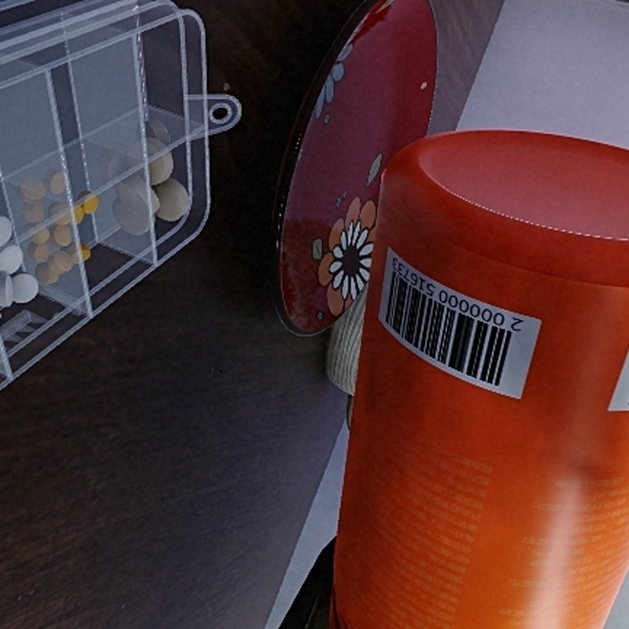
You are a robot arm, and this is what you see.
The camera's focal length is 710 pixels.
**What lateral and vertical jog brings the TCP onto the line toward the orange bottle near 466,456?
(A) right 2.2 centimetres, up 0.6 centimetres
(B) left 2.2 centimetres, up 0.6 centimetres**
(A) right 2.2 centimetres, up 0.6 centimetres

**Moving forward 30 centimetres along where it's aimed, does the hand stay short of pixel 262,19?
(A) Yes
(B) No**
(B) No

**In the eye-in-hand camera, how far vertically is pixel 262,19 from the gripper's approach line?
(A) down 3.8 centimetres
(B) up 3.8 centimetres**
(B) up 3.8 centimetres

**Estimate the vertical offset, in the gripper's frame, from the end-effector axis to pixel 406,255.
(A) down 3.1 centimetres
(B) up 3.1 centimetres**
(B) up 3.1 centimetres

